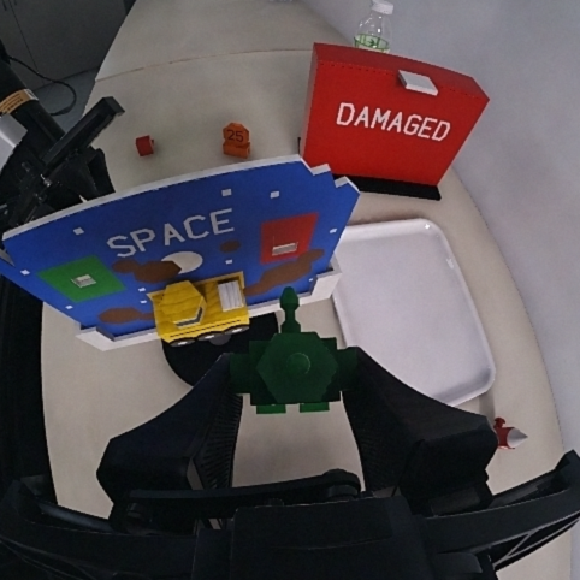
left or right from the jaws to the upright panel at (102, 244)	left
left or right from the jaws to the toy rocket at (512, 438)	right
left or right from the jaws to the moon buggy at (208, 307)	left
left or right from the jaws to the orange sign at (230, 132)	left
gripper-frame vertical shift to the upright panel at (102, 244)	47 mm up
distance camera to the orange sign at (230, 132)	426 mm
the toy rocket at (512, 438) forward distance from tips along the gripper's axis	69 mm
